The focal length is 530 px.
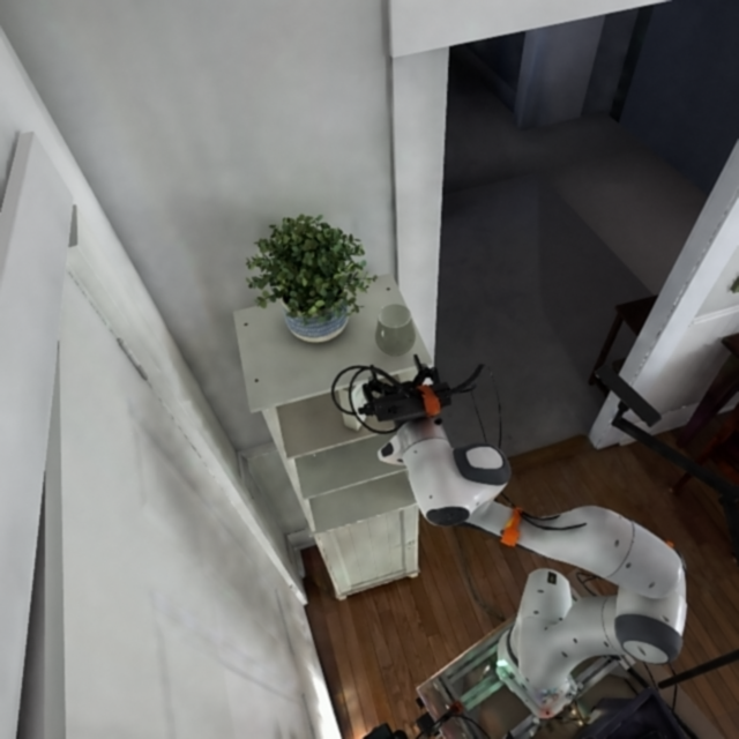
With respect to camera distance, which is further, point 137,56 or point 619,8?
point 619,8

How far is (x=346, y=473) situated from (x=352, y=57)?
1.066 metres

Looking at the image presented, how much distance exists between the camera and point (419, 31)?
950 millimetres

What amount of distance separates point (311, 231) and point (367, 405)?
40.9cm

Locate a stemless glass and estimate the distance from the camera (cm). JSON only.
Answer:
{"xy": [394, 335], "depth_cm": 109.1}

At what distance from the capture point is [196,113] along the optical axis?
3.127ft

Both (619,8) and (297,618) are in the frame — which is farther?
(297,618)

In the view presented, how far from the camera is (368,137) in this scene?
108.8 centimetres

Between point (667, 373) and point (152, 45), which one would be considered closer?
point (152, 45)

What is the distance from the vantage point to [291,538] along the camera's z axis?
8.009 feet

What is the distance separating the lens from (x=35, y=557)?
476mm

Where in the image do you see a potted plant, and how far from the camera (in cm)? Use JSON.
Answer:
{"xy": [325, 314], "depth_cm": 110.7}

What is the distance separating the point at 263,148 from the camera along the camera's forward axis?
1038 mm

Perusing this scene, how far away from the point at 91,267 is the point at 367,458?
989 mm

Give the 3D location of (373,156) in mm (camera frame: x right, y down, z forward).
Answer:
(9, -454, 1122)

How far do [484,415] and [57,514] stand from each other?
8.490 ft

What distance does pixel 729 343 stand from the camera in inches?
86.69

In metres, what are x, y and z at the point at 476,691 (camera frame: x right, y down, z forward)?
(0.290, 0.874, 1.432)

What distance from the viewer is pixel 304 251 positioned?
1.035 m
